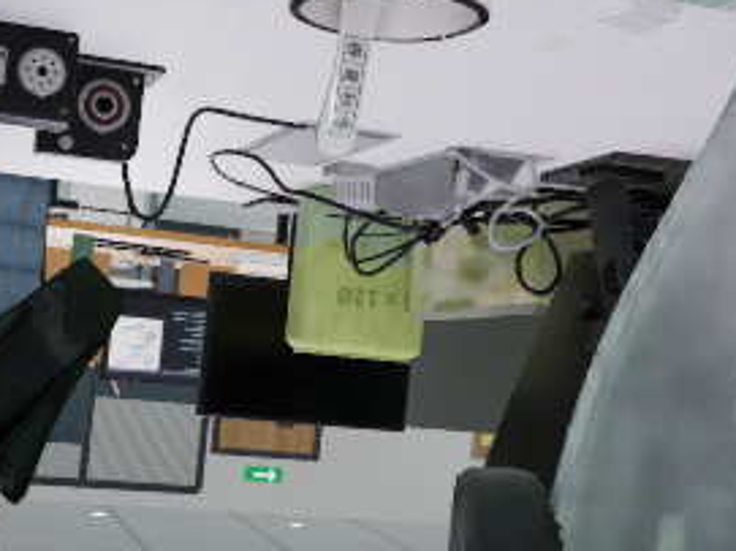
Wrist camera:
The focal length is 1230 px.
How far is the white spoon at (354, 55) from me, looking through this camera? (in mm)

503mm

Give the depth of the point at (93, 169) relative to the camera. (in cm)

180.7cm

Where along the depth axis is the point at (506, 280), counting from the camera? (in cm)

165.8cm

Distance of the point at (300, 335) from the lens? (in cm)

169.6cm

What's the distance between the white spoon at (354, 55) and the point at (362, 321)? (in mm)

1224mm

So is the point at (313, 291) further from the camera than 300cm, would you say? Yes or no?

no

